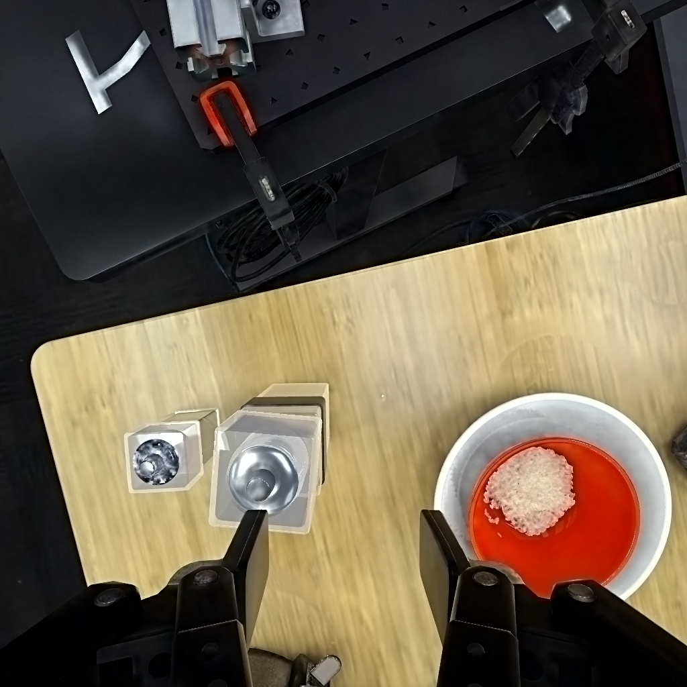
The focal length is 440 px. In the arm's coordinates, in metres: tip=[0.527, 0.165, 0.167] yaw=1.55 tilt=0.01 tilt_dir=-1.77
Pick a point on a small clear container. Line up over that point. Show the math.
Small clear container: at (186, 453)
Spot straight below the gripper: (347, 412)
Gap right in the picture ≈ -0.097 m
Gap up in the picture ≈ -0.010 m
Picture right, in the arm's axes = (cos(yaw), sin(yaw)) = (cos(1.55), sin(1.55)) = (0.021, 1.000)
Picture up, in the arm's axes = (-sin(yaw), cos(yaw)) = (-1.000, 0.021)
Move = gap right * picture right + gap up * picture up = -0.097 * (0.021, 1.000) + (-0.010) * (-1.000, 0.021) = (0.008, -0.097) m
New position = tip + move = (0.527, 0.165) + (0.008, -0.097) = (0.535, 0.068) m
Distance to move = sqrt(0.008^2 + (-0.097)^2) = 0.097 m
Already lined up (within 0.02 m)? 0.097 >= 0.02, so no
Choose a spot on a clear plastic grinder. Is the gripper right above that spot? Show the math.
Clear plastic grinder: at (286, 451)
Spot straight below the gripper: (347, 412)
Gap right in the picture ≈ -0.025 m
Gap up in the picture ≈ 0.014 m, after correcting for the viewing angle (in raw pixels, the point is below the landing spot)
Picture right, in the arm's axes = (cos(yaw), sin(yaw)) = (cos(1.55), sin(1.55)) = (0.021, 1.000)
Picture up, in the arm's axes = (-sin(yaw), cos(yaw)) = (-1.000, 0.021)
Move = gap right * picture right + gap up * picture up = -0.025 * (0.021, 1.000) + 0.014 * (-1.000, 0.021) = (-0.015, -0.025) m
New position = tip + move = (0.527, 0.165) + (-0.015, -0.025) = (0.512, 0.140) m
Distance to move = sqrt((-0.015)^2 + (-0.025)^2) = 0.029 m
Lined up (within 0.02 m)? 0.029 >= 0.02, so no
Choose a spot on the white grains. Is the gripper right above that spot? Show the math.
White grains: at (512, 509)
Spot straight below the gripper: (347, 412)
Gap right in the picture ≈ 0.123 m
Gap up in the picture ≈ -0.069 m
Picture right, in the arm's axes = (cos(yaw), sin(yaw)) = (cos(1.55), sin(1.55)) = (0.021, 1.000)
Picture up, in the arm's axes = (-sin(yaw), cos(yaw)) = (-1.000, 0.021)
Move = gap right * picture right + gap up * picture up = 0.123 * (0.021, 1.000) + (-0.069) * (-1.000, 0.021) = (0.072, 0.122) m
New position = tip + move = (0.527, 0.165) + (0.072, 0.122) = (0.599, 0.287) m
Distance to move = sqrt(0.072^2 + 0.122^2) = 0.142 m
Lined up (within 0.02 m)? 0.142 >= 0.02, so no
